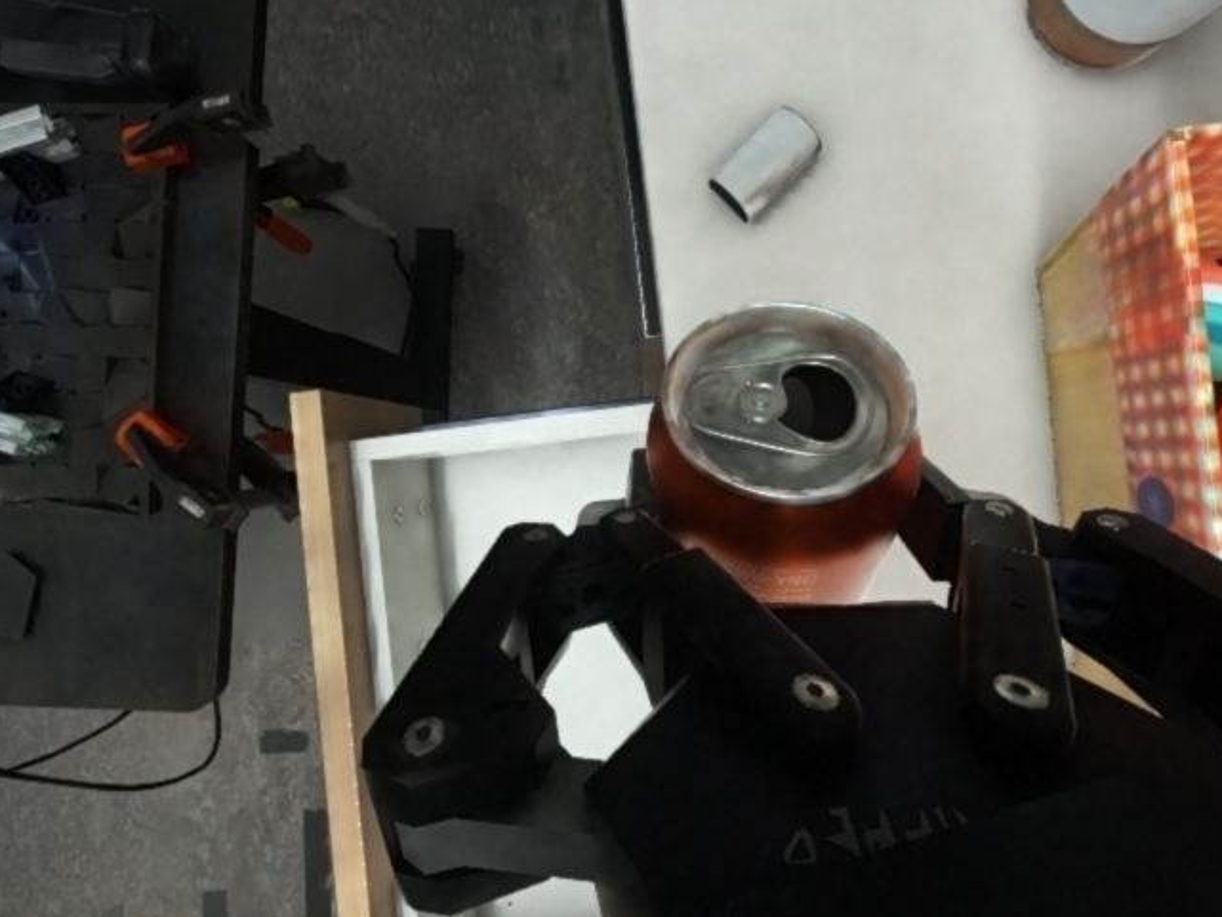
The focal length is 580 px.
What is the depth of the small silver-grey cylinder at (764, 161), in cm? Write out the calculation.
True size ≈ 2.9 cm
Endpoints: (745, 142), (787, 183)
Size in pixels = √((787 - 745)² + (183 - 142)²) = 59 px
Depth = focal length · true size / size in pixels = 580 · 2.9 / 59 = 28.5 cm
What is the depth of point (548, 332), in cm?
116.9
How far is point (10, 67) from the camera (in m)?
0.398
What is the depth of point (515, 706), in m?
0.079
